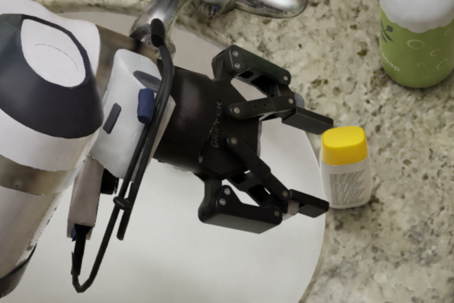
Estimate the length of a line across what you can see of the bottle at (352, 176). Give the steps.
Real size ≈ 4.1 cm
Opposite edges: (321, 180), (371, 175)
Apparent size = sqrt((371 - 321)^2 + (180 - 175)^2) = 50 px
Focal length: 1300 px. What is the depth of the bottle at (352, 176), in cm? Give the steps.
Distance = focal length * real size / apparent size = 1300 * 4.1 / 50 = 106.6 cm
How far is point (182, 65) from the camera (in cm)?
128.7
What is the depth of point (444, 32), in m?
1.059
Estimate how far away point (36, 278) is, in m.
1.224
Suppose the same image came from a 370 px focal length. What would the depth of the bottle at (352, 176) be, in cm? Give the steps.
Distance = focal length * real size / apparent size = 370 * 4.1 / 50 = 30.3 cm
